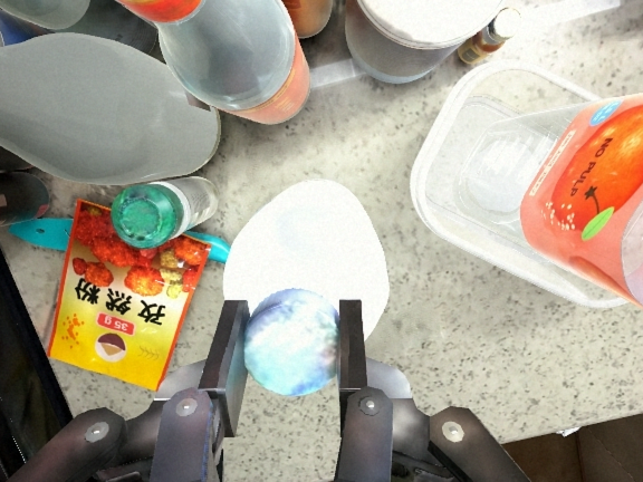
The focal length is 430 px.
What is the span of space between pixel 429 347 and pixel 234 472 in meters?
0.236

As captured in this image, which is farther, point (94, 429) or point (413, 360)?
point (413, 360)

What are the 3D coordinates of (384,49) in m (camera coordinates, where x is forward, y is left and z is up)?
(0.254, -0.038, 0.114)

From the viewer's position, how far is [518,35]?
1.134 feet

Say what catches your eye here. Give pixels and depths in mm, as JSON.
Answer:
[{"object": "dark spice bottle", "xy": [5, 204], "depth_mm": 331}, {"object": "sauce bottle", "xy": [270, 75], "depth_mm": 213}, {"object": "gray bottle", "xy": [70, 87], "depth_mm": 193}]

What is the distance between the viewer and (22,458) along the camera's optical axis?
14.70 inches

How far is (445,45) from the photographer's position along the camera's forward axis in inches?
8.74

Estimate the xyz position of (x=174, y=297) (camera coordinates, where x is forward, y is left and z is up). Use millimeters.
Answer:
(385, 130, -50)

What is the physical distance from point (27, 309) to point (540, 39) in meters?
0.514

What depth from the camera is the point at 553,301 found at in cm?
39.2

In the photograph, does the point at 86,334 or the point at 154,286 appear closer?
the point at 154,286

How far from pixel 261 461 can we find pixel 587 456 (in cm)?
123.5

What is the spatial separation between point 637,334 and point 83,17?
1.682 ft

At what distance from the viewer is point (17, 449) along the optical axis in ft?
1.218

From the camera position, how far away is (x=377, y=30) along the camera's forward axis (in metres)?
0.225

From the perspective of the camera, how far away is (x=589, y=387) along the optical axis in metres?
0.408

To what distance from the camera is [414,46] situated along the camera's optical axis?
0.223m

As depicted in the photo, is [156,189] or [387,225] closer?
[156,189]
